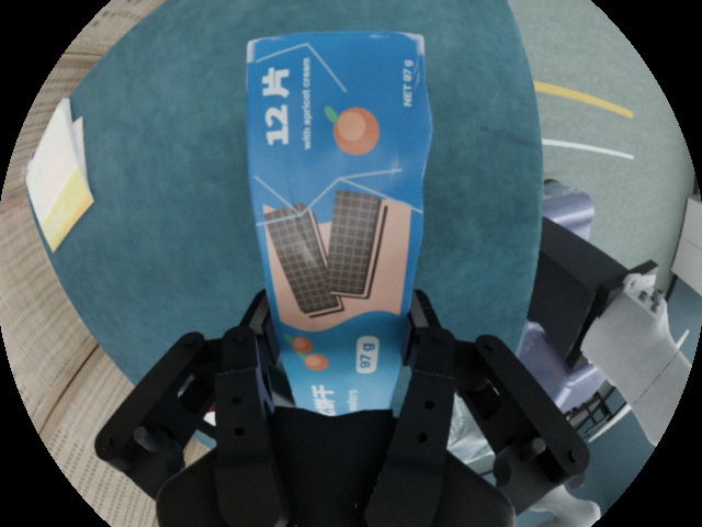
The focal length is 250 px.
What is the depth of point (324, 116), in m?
0.061
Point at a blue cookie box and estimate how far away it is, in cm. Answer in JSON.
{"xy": [350, 103], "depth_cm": 5.9}
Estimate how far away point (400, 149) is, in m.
0.065
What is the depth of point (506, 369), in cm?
6.1
